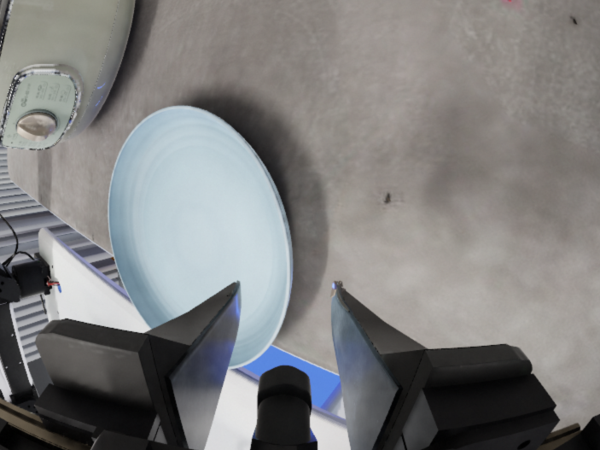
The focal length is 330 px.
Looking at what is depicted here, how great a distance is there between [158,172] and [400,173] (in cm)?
19.3

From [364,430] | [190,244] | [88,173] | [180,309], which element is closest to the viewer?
[364,430]

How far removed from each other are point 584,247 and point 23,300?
1.834 meters

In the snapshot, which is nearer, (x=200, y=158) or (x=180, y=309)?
(x=200, y=158)

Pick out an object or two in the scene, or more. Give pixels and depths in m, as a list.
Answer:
- cooking pot [76,71]: 0.212 m

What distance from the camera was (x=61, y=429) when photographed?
49 mm

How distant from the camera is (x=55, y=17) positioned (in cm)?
17.0

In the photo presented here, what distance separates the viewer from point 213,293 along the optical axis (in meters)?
0.246

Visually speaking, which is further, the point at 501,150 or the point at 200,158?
the point at 200,158

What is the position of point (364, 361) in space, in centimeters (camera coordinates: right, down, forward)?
(1.8, 3.7, 8.4)

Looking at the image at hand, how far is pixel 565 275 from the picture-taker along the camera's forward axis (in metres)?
0.132

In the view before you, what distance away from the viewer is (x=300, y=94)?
187 mm

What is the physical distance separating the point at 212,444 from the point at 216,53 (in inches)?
14.62

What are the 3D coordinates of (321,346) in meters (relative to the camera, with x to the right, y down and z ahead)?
(0.014, 0.082, 0.212)

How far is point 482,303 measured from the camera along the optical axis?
15.7cm

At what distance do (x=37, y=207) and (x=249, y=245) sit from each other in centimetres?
149.3

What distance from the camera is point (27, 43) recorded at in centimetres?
16.3

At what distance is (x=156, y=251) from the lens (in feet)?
0.900
